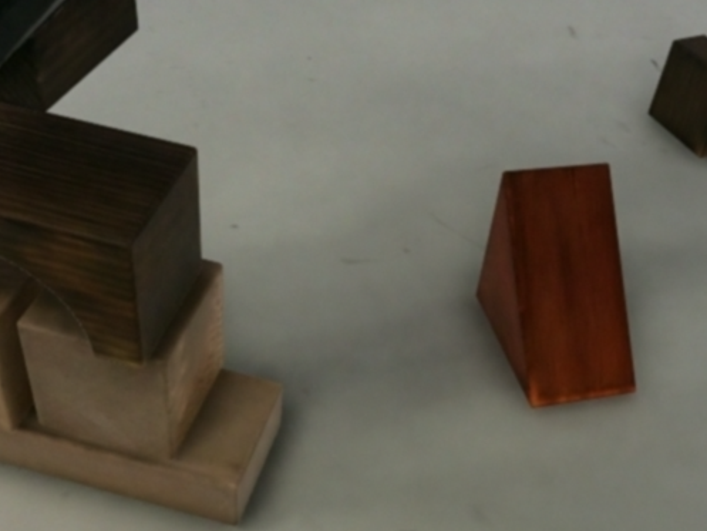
[request] What's the spatial distance between the reddish brown triangular wooden block seen at (538, 237) and the spot at pixel (60, 497)?
[reply] My estimate is 127mm.
[request] What's the spatial distance between the long light wooden block seen at (199, 473) and the spot at pixel (487, 377)?
[reply] My estimate is 82mm.
[request] What's the spatial distance between the light wooden cube seen at (114, 400) and the spot at pixel (546, 222)?
[reply] My estimate is 114mm.
[request] What's the spatial distance between the spot at pixel (253, 312) and the spot at pixel (97, 91)?
[reply] My estimate is 117mm.
